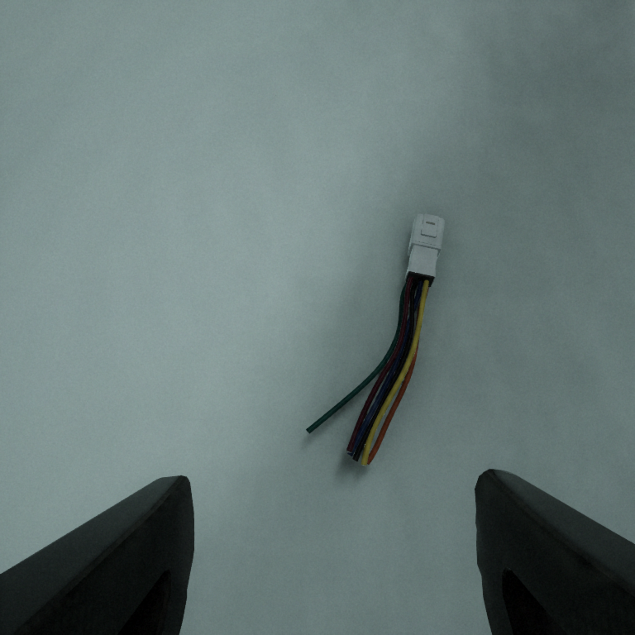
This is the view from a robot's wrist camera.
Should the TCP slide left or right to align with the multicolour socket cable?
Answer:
right
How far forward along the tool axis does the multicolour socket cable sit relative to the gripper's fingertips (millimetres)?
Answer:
104 mm
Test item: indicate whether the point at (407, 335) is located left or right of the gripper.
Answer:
right
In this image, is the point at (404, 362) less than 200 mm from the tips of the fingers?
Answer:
yes
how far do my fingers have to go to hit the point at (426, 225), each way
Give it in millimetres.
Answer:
right 36 mm; up 26 mm; forward 112 mm
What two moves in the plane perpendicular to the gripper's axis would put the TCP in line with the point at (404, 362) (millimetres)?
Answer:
right 25 mm; down 12 mm
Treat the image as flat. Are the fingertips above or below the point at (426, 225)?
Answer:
below
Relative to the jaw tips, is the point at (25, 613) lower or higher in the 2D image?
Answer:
lower
